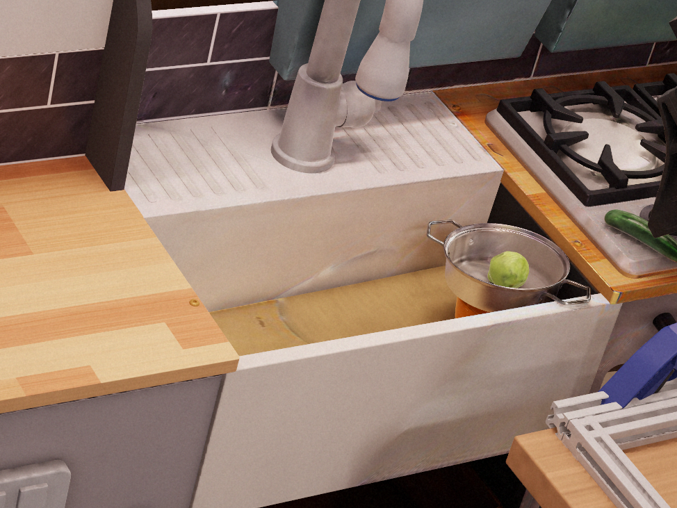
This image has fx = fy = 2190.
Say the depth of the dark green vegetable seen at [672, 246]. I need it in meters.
~1.67 meters
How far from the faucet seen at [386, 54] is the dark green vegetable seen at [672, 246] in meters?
~0.30 meters
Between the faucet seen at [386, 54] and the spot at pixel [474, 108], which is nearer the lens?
the faucet seen at [386, 54]
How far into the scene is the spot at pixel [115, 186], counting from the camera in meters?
~1.61 meters
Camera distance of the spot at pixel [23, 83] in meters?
~1.57 meters
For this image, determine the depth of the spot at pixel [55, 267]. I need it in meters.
~1.53 meters
